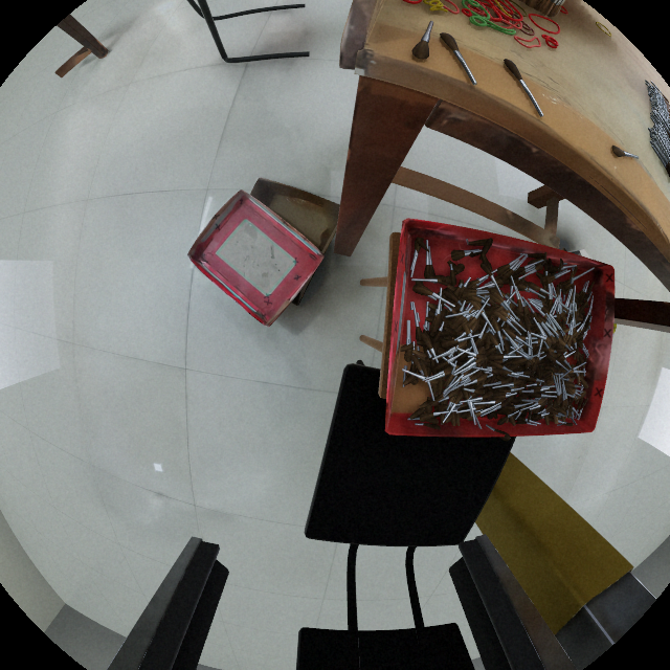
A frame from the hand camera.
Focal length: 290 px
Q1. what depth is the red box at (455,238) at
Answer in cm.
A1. 30.6 centimeters

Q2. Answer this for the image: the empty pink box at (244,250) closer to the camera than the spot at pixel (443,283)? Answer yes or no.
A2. no

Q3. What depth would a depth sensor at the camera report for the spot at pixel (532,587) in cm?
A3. 31.0 centimeters

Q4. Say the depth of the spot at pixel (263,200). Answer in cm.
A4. 78.6 centimeters

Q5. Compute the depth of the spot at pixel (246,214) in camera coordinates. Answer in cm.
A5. 73.6 centimeters

